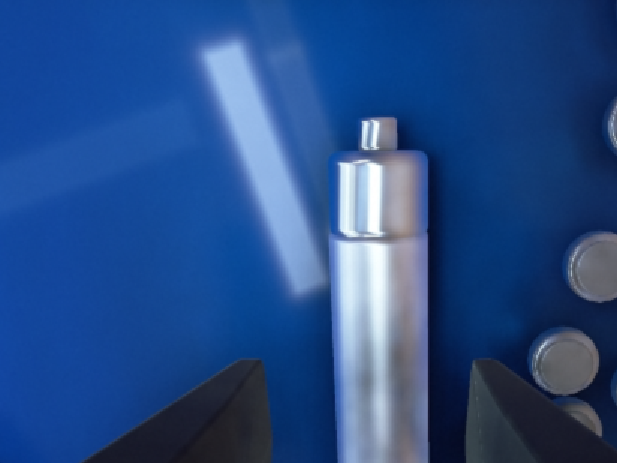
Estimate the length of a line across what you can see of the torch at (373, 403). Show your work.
Physical span ≈ 1.2 cm
Opposite edges: (335, 403), (428, 403)
Apparent span = 428 − 335 = 93 px
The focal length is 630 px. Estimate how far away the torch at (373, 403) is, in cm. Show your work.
Depth = focal length × physical span / apparent span = 630 × 1.2 / 93 = 8.1 cm
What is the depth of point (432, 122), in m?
0.083
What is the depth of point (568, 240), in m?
0.087
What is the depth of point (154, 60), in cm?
8.2
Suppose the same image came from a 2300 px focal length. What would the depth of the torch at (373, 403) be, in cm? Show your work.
Depth = focal length × physical span / apparent span = 2300 × 1.2 / 93 = 29.7 cm
